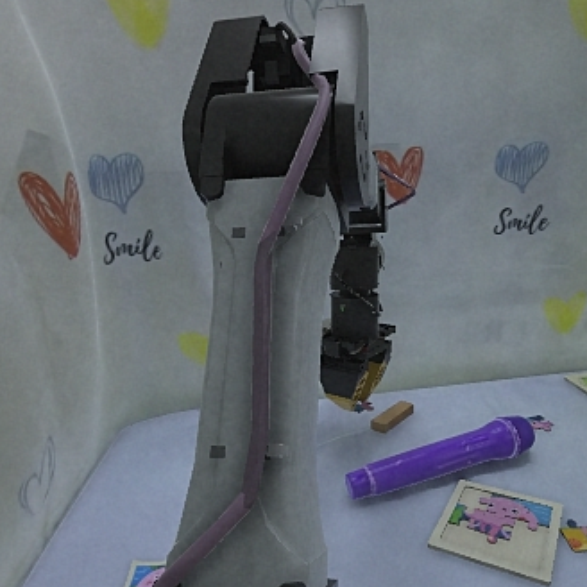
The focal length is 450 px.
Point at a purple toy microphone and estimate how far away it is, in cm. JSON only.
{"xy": [358, 484], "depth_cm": 48.6}
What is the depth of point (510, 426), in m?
0.538
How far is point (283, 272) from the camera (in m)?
0.212
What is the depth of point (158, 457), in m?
0.610
